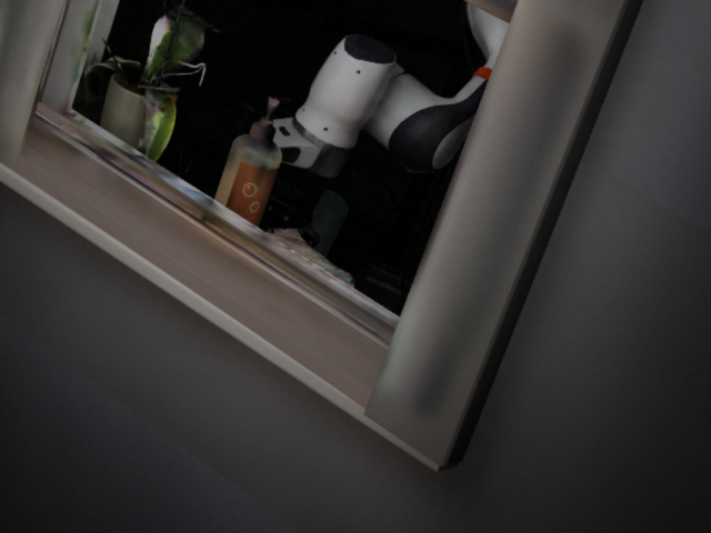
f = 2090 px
**Question:** From this vantage point, how far off is the spot at pixel (x=56, y=56) (m)? No need to be exact. Just the number.
**Answer:** 2.6

**Question:** does the spot at pixel (x=366, y=531) sit further than 4 m away from the lens
Answer yes or no.
**Answer:** no

**Question:** What depth would a depth sensor at the camera report for the orchid at (x=122, y=89) (m)? No need to be exact. Just the number.
**Answer:** 2.6

**Question:** How far is the spot at pixel (x=154, y=333) from where the picture was taken (m)? No need to be exact. Just the number.
**Answer:** 2.4

**Question:** What's the depth to the spot at pixel (x=110, y=312) (m)? No need to be exact. Just the number.
**Answer:** 2.5

**Question:** Guess how far the spot at pixel (x=566, y=254) is from the lens. Report lengths in m. No need to be exact. Just the number.
**Answer:** 2.1

**Question:** 1 m: is the spot at pixel (x=147, y=66) farther than that from the camera? Answer yes or no.
**Answer:** yes

